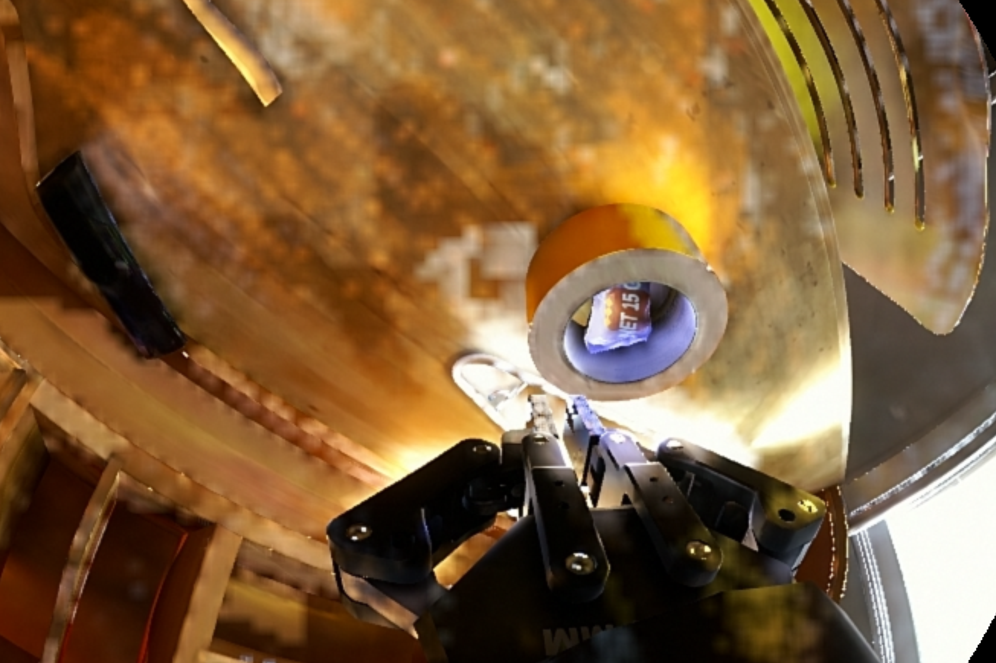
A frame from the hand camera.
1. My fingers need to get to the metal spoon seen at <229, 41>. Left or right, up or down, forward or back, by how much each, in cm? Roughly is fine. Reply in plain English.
Should be 16 cm left, 19 cm up and 2 cm forward.
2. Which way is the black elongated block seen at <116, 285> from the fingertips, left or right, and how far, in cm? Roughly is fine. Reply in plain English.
It's 32 cm left.
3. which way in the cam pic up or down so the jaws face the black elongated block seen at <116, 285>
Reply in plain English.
Up in the wrist-cam view.
